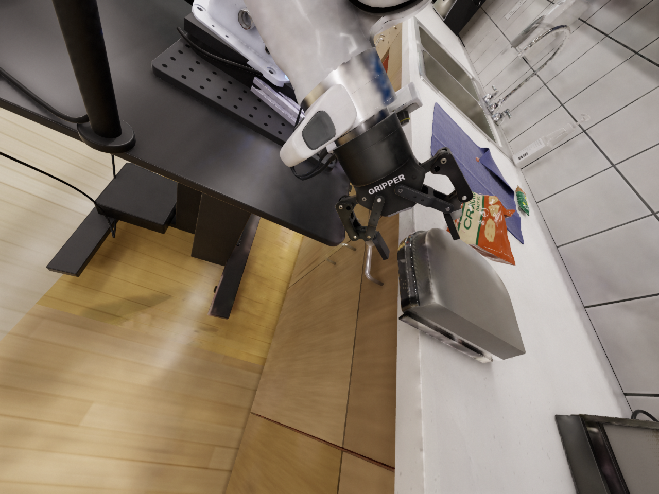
[INFO] straight-line distance the bottle seen at (519,159) to the cabinet door seen at (310,314) (cm): 99
[INFO] range to the tap spout seen at (538,39) (cm): 87
[INFO] straight-line distance the tap spout seen at (538,39) to the surface at (25,396) (cm): 197
[INFO] camera depth of the cabinet door seen at (310,314) (cm): 69
[INFO] the bottle seen at (519,159) depth (from camera) (cm): 93
[INFO] the surface at (237,10) camera distance (cm): 36
